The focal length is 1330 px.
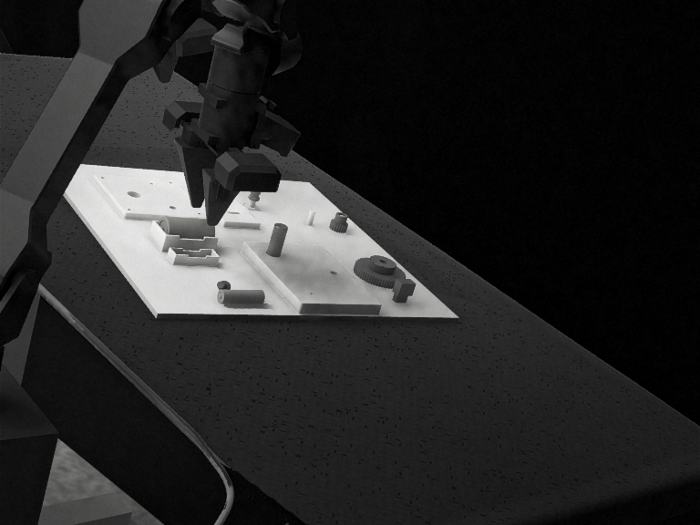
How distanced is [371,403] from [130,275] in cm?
29.5

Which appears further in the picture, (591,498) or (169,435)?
(169,435)

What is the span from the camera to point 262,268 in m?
1.497

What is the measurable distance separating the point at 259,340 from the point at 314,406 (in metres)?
0.125

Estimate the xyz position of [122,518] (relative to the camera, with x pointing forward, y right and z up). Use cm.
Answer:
(235.3, -40.2, -45.2)

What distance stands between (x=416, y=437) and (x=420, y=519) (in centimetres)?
14.1

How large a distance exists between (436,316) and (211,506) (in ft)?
3.570

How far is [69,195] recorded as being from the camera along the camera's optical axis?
1.549 m

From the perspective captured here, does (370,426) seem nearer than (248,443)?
No

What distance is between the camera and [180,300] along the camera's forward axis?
4.518 feet

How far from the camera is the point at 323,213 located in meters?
1.736

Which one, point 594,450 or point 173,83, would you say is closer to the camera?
point 594,450

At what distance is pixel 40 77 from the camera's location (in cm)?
194.0

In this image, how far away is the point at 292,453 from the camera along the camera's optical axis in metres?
1.175

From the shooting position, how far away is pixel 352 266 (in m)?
1.597

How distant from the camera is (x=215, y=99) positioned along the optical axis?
1391 millimetres

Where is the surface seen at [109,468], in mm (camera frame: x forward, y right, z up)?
(2498, -450, -387)

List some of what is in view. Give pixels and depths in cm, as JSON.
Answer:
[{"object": "large grey cylinder", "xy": [185, 224], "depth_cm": 148.8}, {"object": "grey peg", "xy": [276, 240], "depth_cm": 151.2}, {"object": "large grey gear", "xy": [363, 269], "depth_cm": 157.2}]
